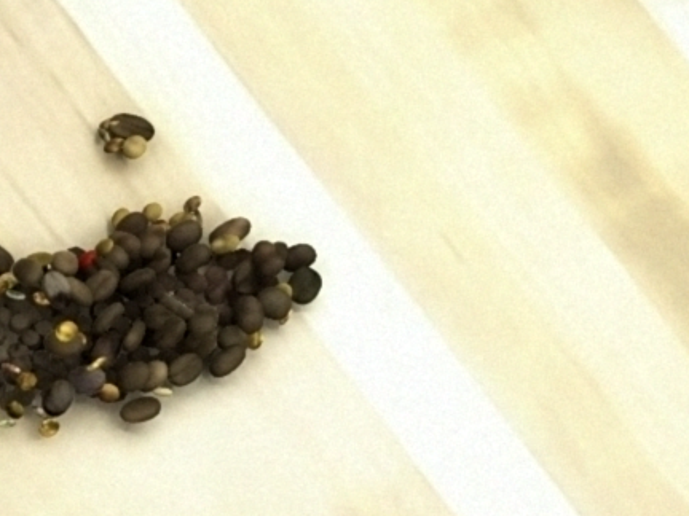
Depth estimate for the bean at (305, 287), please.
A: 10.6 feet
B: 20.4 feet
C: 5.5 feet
C
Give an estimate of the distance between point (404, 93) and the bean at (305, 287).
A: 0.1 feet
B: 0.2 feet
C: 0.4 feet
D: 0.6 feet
B
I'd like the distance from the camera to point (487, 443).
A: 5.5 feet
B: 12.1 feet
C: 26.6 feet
A
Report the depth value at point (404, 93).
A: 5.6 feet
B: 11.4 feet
A
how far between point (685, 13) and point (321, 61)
0.3 feet.
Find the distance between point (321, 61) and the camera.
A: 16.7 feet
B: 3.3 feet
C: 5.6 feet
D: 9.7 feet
C
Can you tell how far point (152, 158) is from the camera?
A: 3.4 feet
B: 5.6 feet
B
